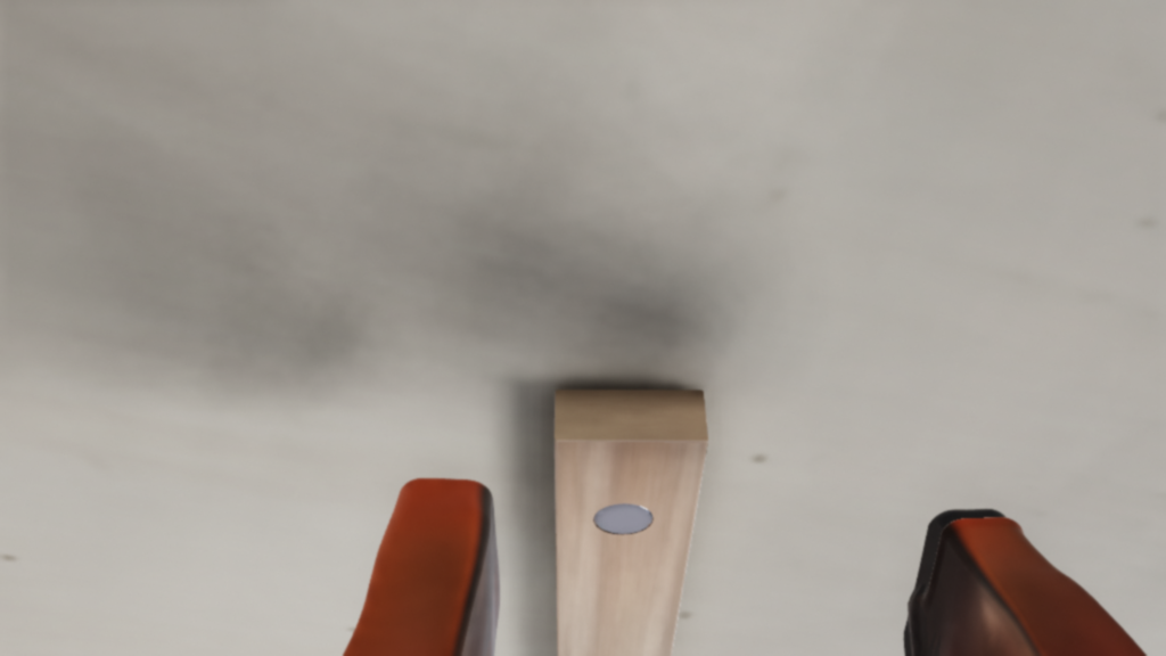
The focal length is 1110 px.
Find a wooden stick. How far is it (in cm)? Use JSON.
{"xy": [638, 461], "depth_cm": 13.0}
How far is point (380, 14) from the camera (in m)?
0.09
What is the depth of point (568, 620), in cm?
16.1
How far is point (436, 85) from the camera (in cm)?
9.8
